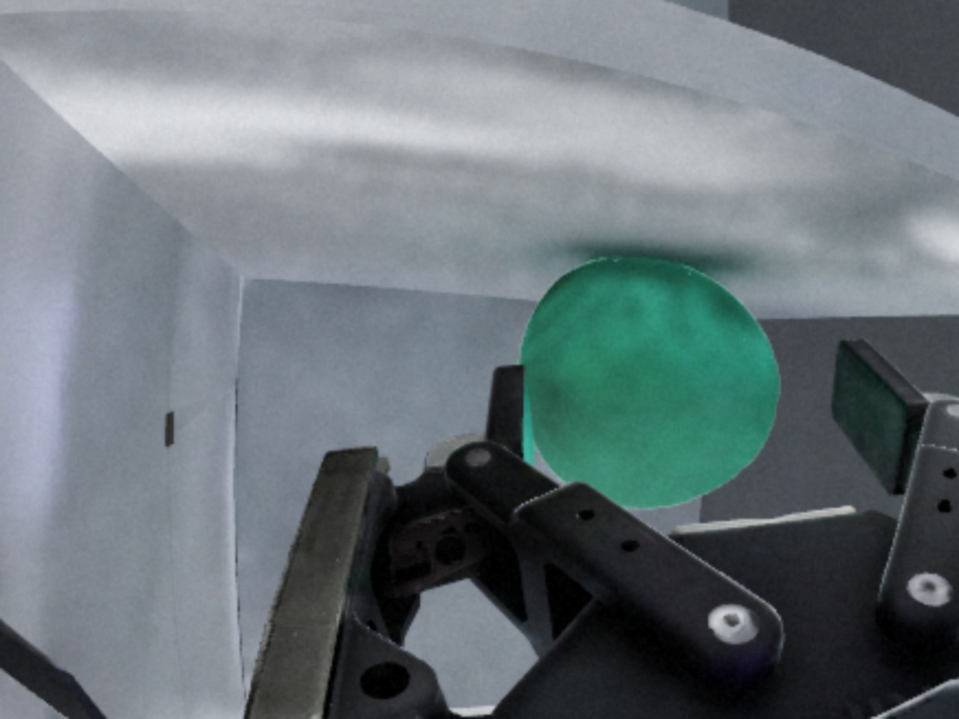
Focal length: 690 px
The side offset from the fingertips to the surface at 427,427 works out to 8.8 centimeters left.
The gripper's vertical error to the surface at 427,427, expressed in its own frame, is 8.4 centimeters down.
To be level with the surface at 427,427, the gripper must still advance 12.0 centimeters.
